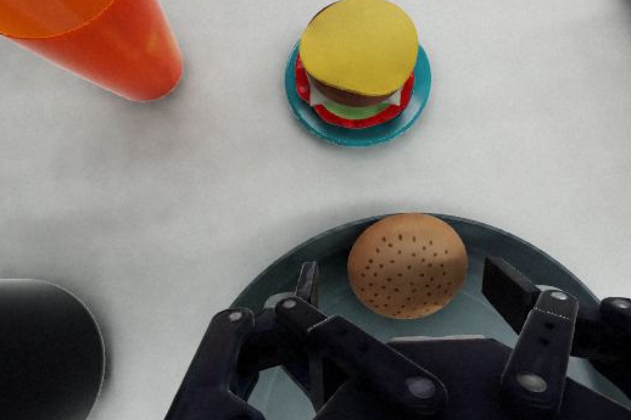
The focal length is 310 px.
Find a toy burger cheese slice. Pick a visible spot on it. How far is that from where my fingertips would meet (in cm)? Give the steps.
Where the fingertips would meet: pixel (397, 265), depth ≈ 17.2 cm
Toy burger cheese slice: pixel (368, 57), depth ≈ 17.3 cm
Ahead = object depth - fingertip depth = 17.3 - 17.2 = 0.1 cm
Right of the fingertips ≈ -1.6 cm
Down from the fingertips ≈ -11.7 cm
Straight-line distance = √(ahead² + right² + down²) = √(0.1² + (-1.6)² + (-11.7)²) = 11.8 cm
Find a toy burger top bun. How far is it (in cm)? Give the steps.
Location: (406, 280)
Edges: (354, 292), (460, 239)
Size in pixels = √((460 - 354)² + (292 - 239)²) = 119 px
Actual size ≈ 6.4 cm
Depth = focal length · actual size / size in pixels = 310 · 6.4 / 119 = 16.7 cm
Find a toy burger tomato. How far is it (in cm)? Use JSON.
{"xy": [329, 116], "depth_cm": 19.5}
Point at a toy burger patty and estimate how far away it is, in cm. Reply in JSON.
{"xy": [347, 96], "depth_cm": 17.4}
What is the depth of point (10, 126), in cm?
21.0
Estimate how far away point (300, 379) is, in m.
0.107
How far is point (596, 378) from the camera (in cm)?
18.1
